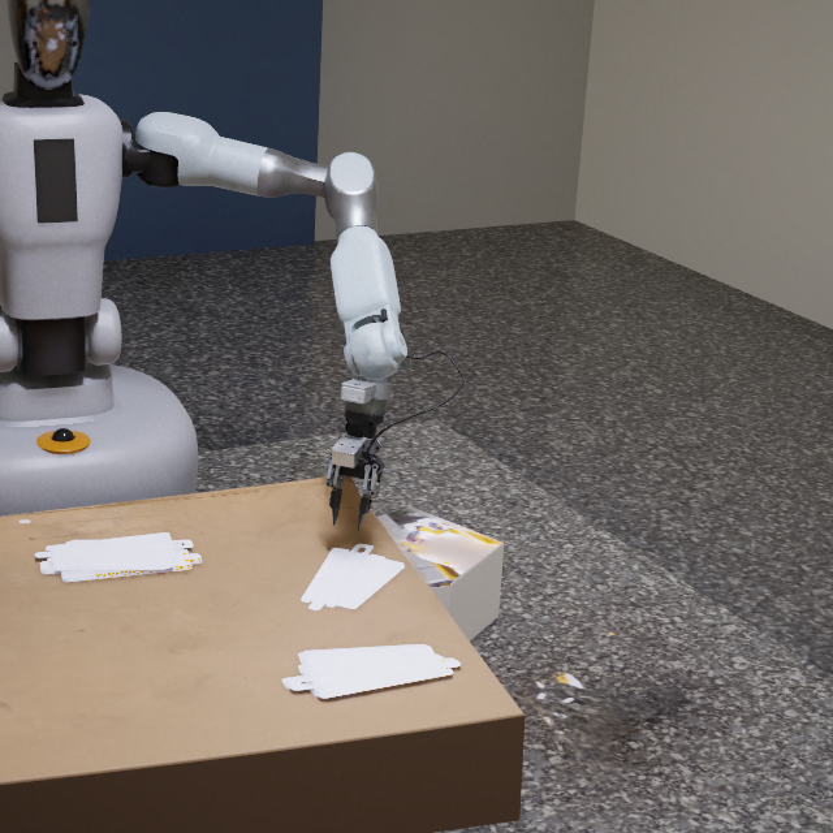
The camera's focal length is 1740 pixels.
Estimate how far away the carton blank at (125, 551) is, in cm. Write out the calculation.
Actual span ≈ 22.8 cm
Endpoints: (38, 552), (175, 551)
Span in pixels = √((175 − 38)² + (552 − 551)²) = 137 px
Distance = focal length × actual span / span in pixels = 1740 × 22.8 / 137 = 289.6 cm
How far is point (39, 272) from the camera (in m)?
3.073
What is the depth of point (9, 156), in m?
2.991
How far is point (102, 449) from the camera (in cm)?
316.6
